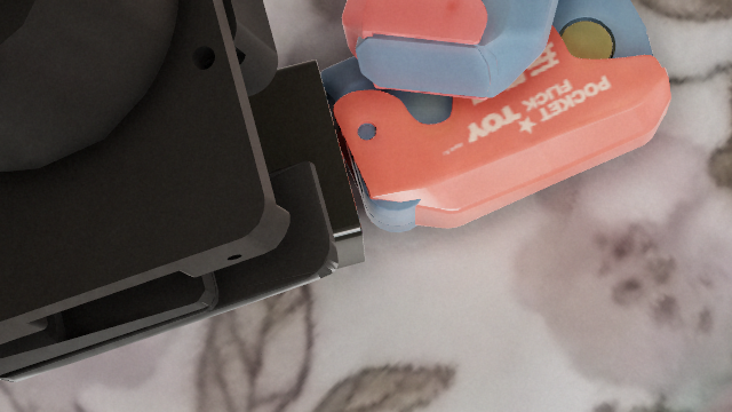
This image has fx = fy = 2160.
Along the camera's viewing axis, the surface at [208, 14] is three hundred fifty-two millimetres out.
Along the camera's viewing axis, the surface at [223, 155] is three hundred forty-six millimetres out.
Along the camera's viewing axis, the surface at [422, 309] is four hundred eighty millimetres out.
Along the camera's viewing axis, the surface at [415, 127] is four hundred sixty-seven millimetres out.
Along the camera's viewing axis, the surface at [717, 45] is four hundred ninety-three millimetres out.
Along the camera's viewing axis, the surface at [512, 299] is four hundred eighty millimetres out.
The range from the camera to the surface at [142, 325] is three hundred seventy-two millimetres.
